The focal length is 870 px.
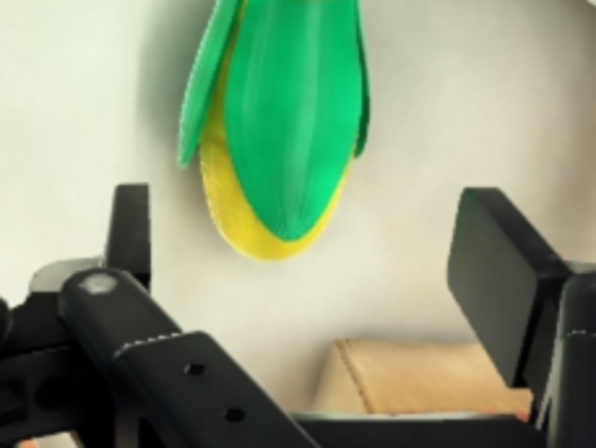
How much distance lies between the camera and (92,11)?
222mm

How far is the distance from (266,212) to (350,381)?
7.1 centimetres

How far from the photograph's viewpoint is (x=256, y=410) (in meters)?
0.092

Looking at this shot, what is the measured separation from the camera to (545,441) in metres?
0.105

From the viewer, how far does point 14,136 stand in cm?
23.0

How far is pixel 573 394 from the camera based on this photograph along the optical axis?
0.332 feet

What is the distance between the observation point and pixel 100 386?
0.122 meters

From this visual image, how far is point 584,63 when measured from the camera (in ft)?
0.891

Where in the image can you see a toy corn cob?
(261, 61)

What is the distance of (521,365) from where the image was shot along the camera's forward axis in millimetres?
147

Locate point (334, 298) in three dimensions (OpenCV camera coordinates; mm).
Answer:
(11, 24, 284)

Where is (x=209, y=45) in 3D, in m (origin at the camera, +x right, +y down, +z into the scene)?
(-0.022, -0.042, 0.209)

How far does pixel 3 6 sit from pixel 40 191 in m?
0.052
